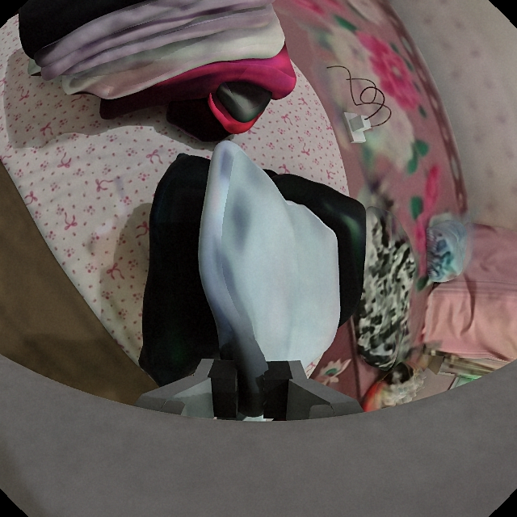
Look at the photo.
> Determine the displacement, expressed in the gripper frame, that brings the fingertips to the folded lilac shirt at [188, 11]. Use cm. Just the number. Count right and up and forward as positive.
(-7.7, 32.7, 8.0)
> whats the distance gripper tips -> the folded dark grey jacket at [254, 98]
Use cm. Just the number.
36.7
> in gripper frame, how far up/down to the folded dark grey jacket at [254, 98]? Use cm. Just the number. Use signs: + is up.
28.5
